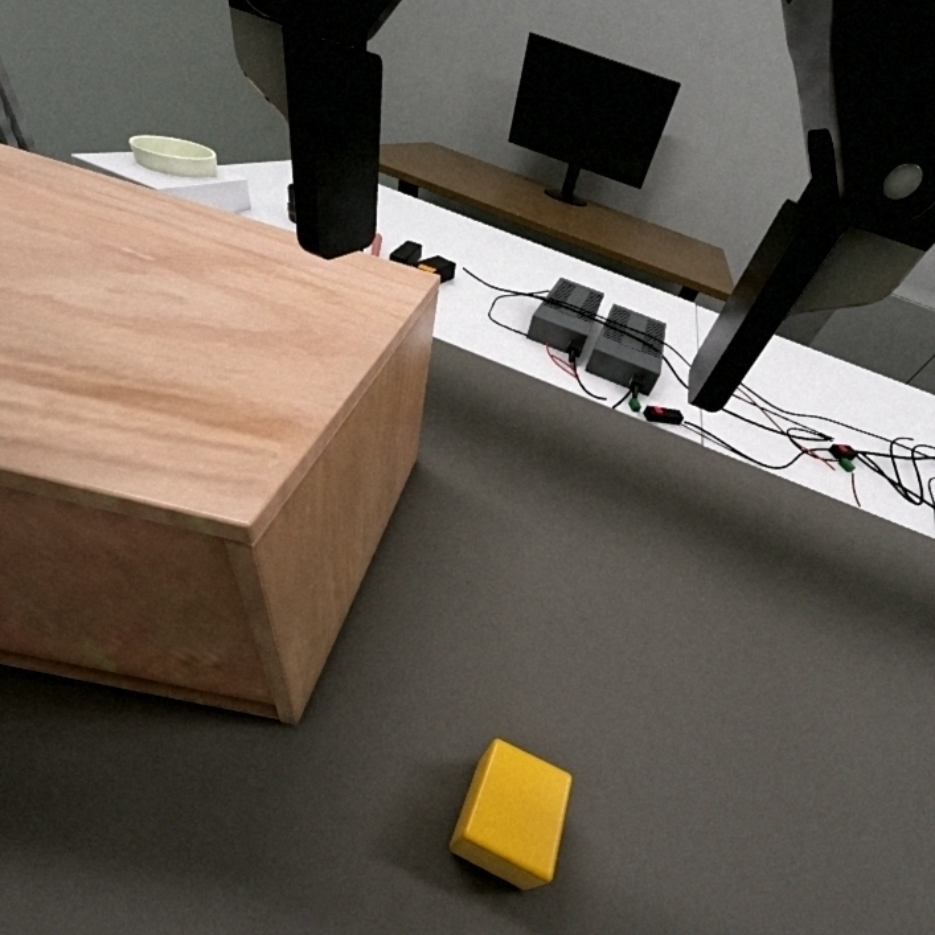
Check whether the width of the yellow block at [525, 817] is under 0.031 m. True or false?
false
